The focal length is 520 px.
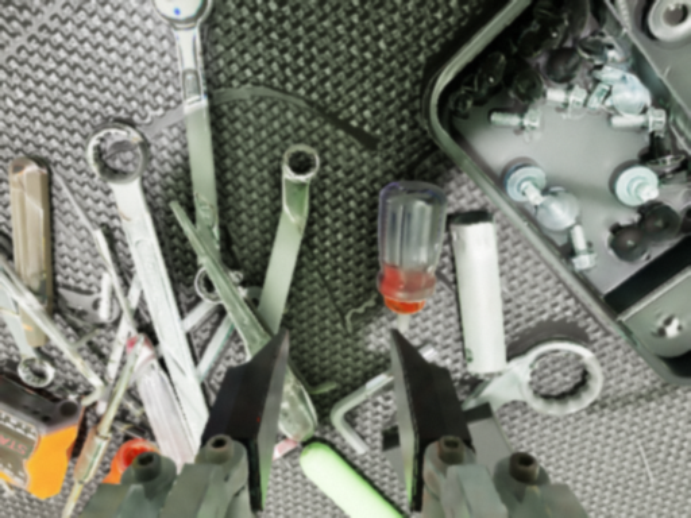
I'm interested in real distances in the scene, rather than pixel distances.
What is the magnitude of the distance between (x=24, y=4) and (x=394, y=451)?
0.241 m

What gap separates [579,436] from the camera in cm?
25.6

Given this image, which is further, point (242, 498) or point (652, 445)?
point (652, 445)

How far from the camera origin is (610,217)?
0.212m

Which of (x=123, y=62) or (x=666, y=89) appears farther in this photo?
(x=123, y=62)

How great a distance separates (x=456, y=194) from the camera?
8.42 inches

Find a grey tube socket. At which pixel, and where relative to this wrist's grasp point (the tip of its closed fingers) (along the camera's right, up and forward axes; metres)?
(467, 228), offset (0.049, 0.037, 0.034)

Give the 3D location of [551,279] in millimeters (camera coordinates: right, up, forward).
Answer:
(90, -9, 226)

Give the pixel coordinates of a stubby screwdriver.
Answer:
(398, 221)

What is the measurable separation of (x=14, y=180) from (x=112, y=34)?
0.070 metres

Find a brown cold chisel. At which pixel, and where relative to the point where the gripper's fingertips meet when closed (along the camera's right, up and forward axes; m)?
[30,200], offset (-0.126, 0.049, 0.043)

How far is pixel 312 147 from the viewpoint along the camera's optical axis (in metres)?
0.209

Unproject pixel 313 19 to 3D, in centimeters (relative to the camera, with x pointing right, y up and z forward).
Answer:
(-1.2, 8.9, 19.2)

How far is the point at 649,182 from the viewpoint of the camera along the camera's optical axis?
0.665 ft

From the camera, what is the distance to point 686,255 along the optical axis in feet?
0.675

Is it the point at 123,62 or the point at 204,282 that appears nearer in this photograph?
the point at 123,62

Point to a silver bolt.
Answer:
(514, 119)

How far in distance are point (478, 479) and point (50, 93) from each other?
0.210 meters

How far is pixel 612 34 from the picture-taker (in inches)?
7.07

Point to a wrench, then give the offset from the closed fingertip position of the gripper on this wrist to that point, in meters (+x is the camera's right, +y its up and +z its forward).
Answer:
(190, 54), offset (-0.056, 0.101, 0.026)

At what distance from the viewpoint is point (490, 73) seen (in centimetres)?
18.5

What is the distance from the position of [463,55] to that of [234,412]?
13.6cm
